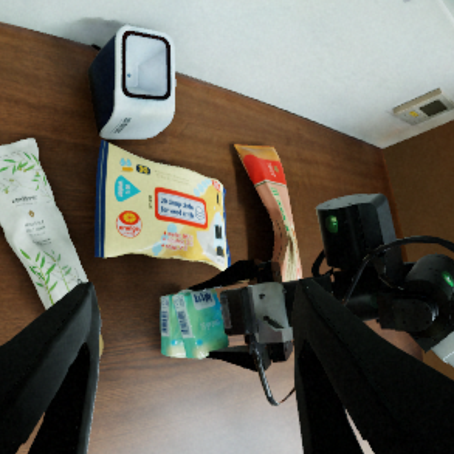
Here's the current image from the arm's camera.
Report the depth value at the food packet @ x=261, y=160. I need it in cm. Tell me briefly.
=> In camera coordinates, the food packet @ x=261, y=160 has a depth of 65.3 cm.
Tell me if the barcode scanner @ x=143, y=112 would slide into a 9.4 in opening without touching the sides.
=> Yes.
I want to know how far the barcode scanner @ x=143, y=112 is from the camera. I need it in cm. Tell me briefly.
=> The distance from the camera to the barcode scanner @ x=143, y=112 is 48.7 cm.
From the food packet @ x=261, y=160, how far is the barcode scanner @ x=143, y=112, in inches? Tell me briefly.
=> The distance of the food packet @ x=261, y=160 from the barcode scanner @ x=143, y=112 is about 9.4 in.
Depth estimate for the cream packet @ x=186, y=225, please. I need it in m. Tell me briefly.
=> The camera is separated from the cream packet @ x=186, y=225 by 0.499 m.
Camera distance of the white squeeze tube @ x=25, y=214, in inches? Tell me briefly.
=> The white squeeze tube @ x=25, y=214 is at a depth of 15.1 in.
